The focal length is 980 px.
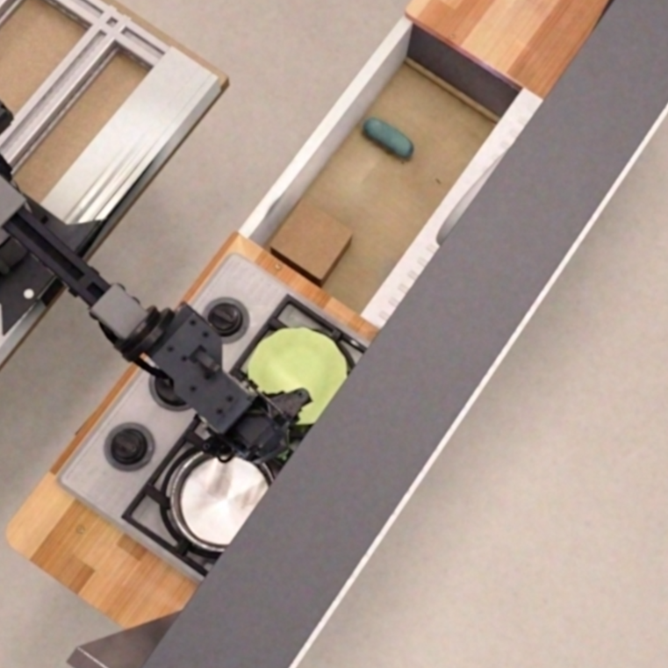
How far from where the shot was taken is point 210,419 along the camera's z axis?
27.82 inches

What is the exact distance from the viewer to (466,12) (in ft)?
3.63

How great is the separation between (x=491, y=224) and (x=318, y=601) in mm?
203

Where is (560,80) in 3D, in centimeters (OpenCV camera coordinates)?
(11.9, -13.3, 51.1)

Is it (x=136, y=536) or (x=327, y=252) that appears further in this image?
(x=327, y=252)

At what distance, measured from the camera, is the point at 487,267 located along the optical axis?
1.595 feet

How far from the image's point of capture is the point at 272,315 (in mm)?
995

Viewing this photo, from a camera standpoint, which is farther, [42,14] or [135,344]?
[42,14]

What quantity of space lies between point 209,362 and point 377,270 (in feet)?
1.53

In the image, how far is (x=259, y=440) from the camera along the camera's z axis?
0.74m

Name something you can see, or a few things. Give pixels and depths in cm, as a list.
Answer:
- knob (135, 444): 95.6 cm
- teal capsule (399, 147): 114.6 cm

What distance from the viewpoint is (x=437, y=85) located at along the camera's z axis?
1.19 meters

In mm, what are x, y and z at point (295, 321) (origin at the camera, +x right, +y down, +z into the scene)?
(-39, -13, 1004)

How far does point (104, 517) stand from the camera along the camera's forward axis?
0.96 meters

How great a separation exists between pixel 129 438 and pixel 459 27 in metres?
0.58

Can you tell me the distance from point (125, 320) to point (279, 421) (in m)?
0.14

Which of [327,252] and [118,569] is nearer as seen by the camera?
[118,569]

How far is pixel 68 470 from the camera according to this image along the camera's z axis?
96.2 centimetres
